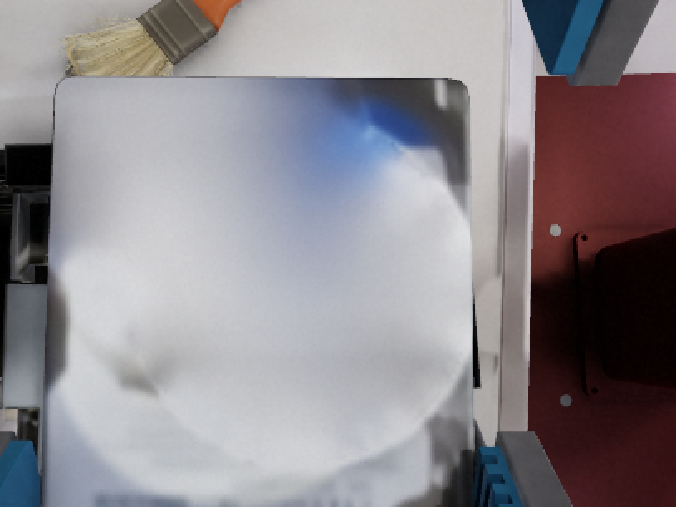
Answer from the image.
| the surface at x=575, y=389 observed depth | 705 mm. |
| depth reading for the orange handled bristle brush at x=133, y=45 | 280 mm. |
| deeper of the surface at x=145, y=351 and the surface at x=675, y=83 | The surface at x=675, y=83. |
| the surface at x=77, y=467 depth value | 106 mm. |
